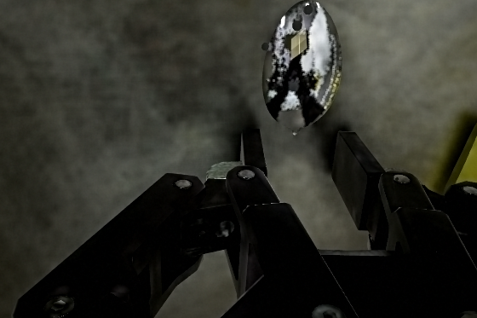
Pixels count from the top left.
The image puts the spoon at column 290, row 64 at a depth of 6.0 inches.
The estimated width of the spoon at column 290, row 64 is 1.2 inches.
